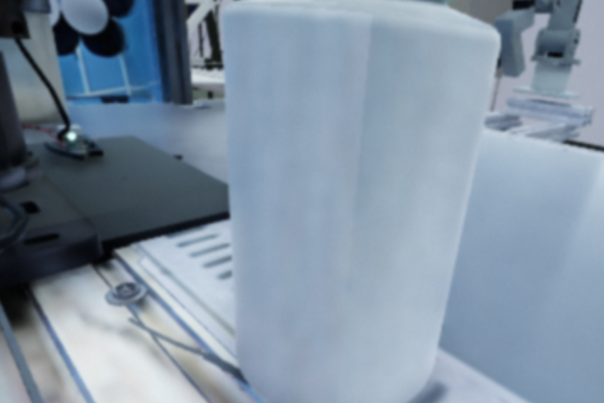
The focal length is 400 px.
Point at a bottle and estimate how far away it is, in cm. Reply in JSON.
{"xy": [388, 75], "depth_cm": 6.5}
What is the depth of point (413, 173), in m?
0.074
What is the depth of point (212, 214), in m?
0.194
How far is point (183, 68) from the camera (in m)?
0.525
